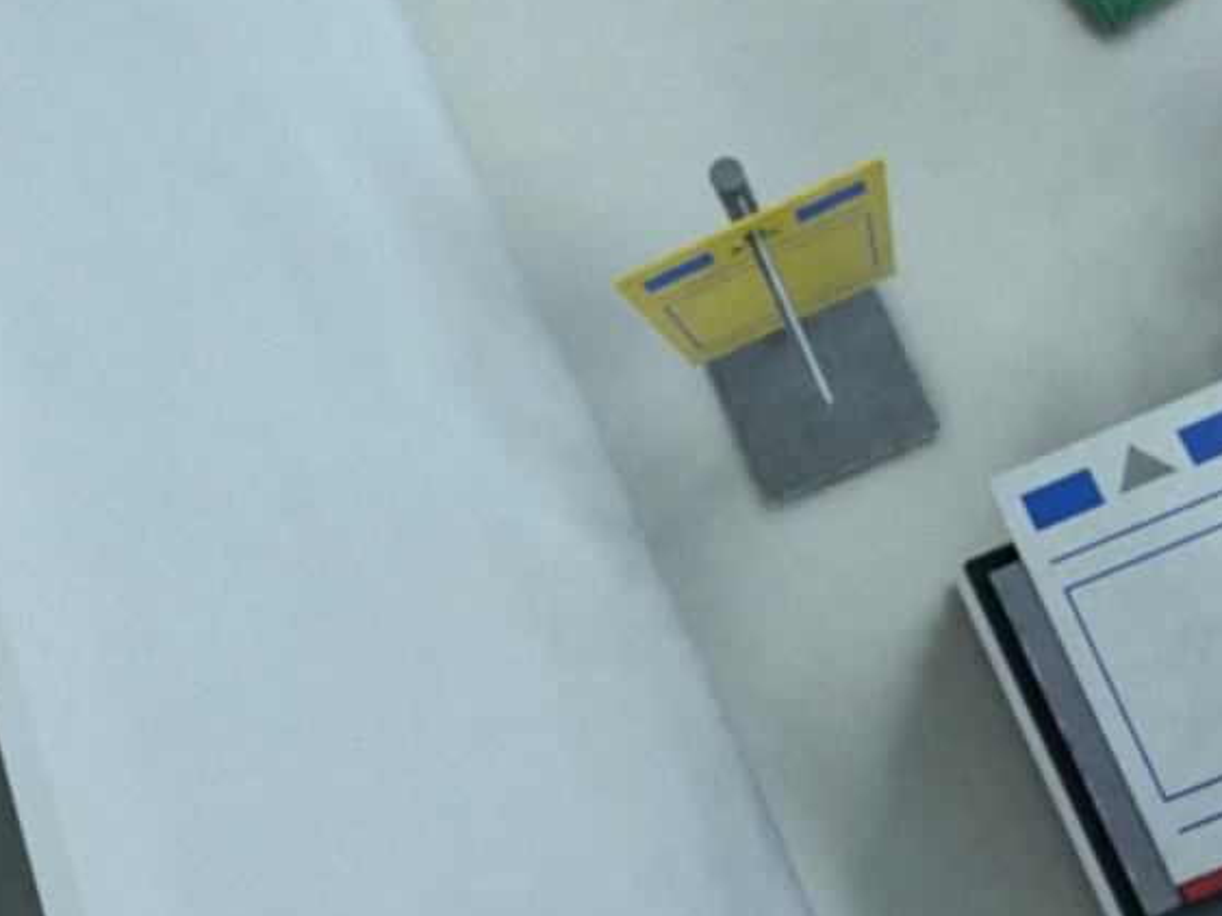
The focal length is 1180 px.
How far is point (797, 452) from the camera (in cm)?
57.8
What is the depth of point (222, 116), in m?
0.31
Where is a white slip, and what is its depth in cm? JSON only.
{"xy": [1212, 639], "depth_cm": 39.2}
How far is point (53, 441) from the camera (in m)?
0.18
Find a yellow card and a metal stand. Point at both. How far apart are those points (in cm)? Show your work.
Yellow card: at (726, 296), depth ≈ 45.6 cm
Metal stand: at (821, 378), depth ≈ 38.7 cm
Gap across the image ≈ 4.2 cm
Depth gap = 45.6 − 38.7 = 6.9 cm
Total distance = √(gap across the image² + depth gap²) = √(4.2² + 6.9²) = 8.1 cm
